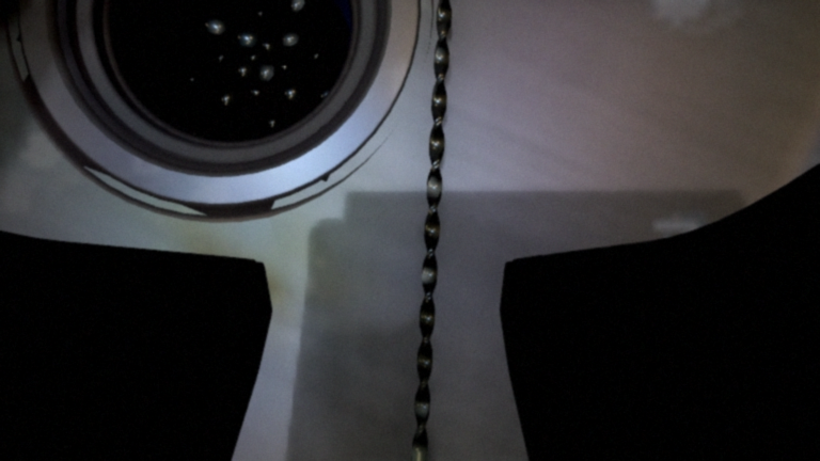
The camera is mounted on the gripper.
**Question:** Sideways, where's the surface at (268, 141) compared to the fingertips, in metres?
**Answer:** 0.035 m to the left

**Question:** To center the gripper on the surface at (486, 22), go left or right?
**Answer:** Right

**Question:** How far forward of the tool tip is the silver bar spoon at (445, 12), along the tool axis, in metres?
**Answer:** 0.088 m

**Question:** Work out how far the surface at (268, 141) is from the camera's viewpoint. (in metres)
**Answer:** 0.180 m

